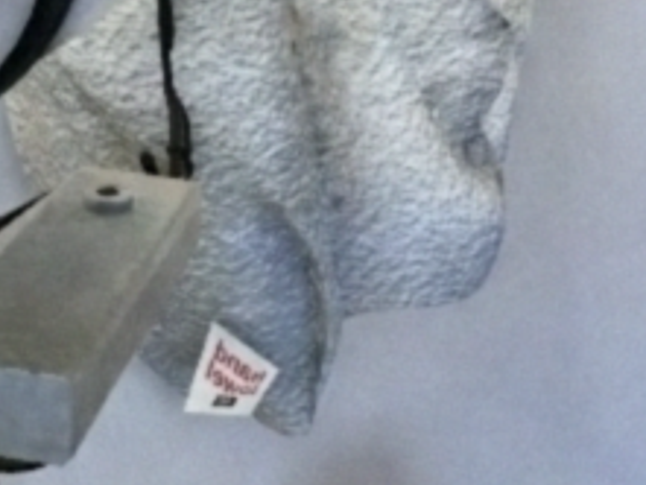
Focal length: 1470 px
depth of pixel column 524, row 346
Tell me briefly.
Maybe 662 millimetres.
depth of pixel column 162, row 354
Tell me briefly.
Maybe 600 millimetres.
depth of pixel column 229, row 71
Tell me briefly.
Maybe 476 millimetres.
